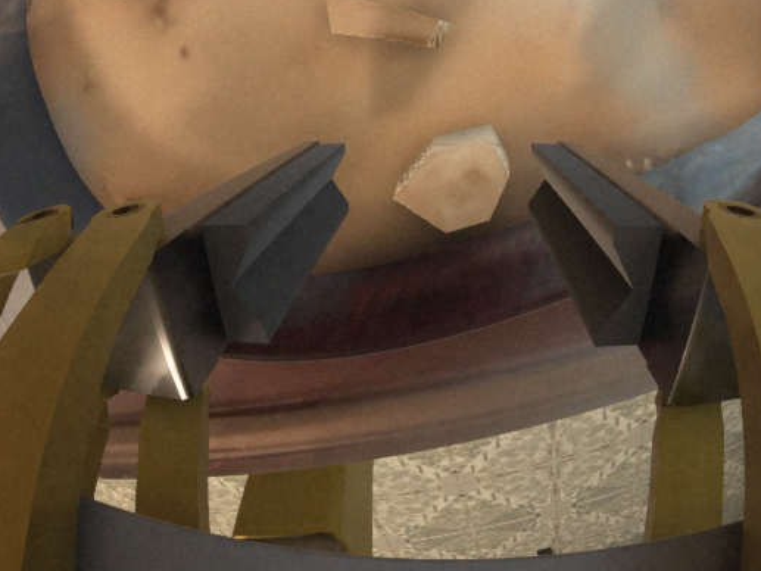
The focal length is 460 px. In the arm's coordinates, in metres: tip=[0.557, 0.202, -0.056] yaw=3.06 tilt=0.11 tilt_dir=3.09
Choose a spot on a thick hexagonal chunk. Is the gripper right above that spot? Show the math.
Thick hexagonal chunk: at (448, 177)
Going straight down, the gripper lands at: (434, 164)
Gap right in the picture ≈ 0.004 m
Gap up in the picture ≈ -0.005 m
Picture right, in the arm's axes = (cos(yaw), sin(yaw)) = (cos(3.06), sin(3.06)) = (-0.997, 0.082)
Picture up, in the arm's axes = (-sin(yaw), cos(yaw)) = (-0.082, -0.997)
Move = gap right × picture right + gap up × picture up = 0.004 × (-0.997, 0.082) + (-0.005) × (-0.082, -0.997) = (-0.004, 0.005) m
Goal = tip + move = (0.557, 0.202) + (-0.004, 0.005) = (0.553, 0.207) m
Distance to move = √((-0.004)² + 0.005²) = 0.006 m
Lined up (within 0.02 m)? 0.006 < 0.02, so yes
